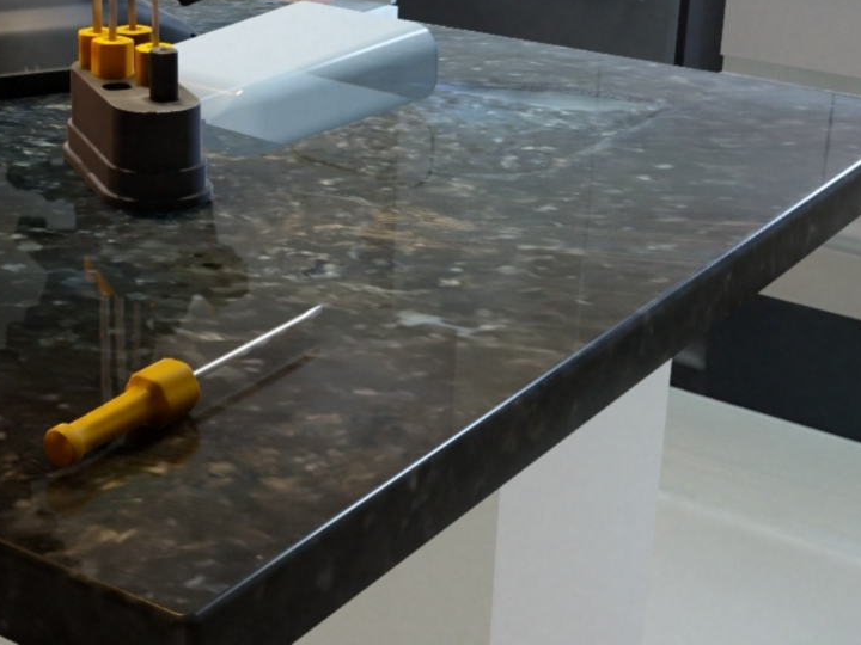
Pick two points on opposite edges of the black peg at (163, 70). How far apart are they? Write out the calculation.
True size ≈ 2.3 cm
Edges: (163, 46), (163, 102)
Size in pixels = 102 - 46 = 56 px
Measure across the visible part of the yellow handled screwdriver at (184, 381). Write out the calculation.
True size ≈ 1.5 cm
Edges: (171, 358), (196, 402)
Size in pixels = √((196 - 171)² + (402 - 358)²) = 51 px
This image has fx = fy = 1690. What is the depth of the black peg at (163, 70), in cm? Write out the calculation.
Distance from the camera = focal length · true size / size in pixels = 1690 · 2.3 / 56 = 69.4 cm
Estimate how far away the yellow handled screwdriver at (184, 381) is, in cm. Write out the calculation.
Distance from the camera = focal length · true size / size in pixels = 1690 · 1.5 / 51 = 49.7 cm
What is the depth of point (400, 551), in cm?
48.9
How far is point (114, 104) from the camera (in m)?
0.69
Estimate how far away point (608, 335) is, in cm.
58.3
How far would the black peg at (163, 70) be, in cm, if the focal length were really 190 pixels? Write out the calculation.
Distance from the camera = focal length · true size / size in pixels = 190 · 2.3 / 56 = 7.8 cm
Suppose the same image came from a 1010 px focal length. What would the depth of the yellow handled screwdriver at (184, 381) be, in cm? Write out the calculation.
Distance from the camera = focal length · true size / size in pixels = 1010 · 1.5 / 51 = 29.7 cm
